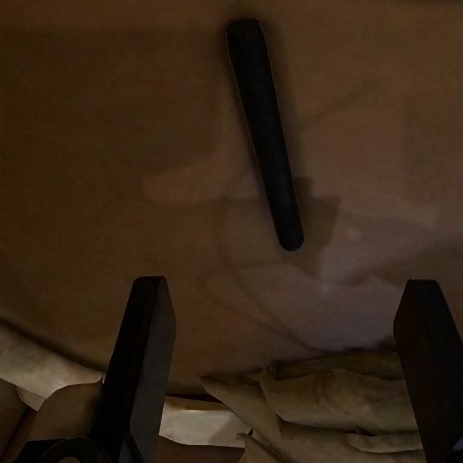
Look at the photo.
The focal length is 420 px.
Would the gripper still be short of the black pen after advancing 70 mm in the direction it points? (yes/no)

No.

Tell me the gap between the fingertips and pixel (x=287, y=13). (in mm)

76

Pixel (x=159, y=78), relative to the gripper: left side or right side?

left

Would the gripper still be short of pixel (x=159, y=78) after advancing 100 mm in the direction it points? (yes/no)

No.

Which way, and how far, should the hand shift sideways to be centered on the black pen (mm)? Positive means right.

-5

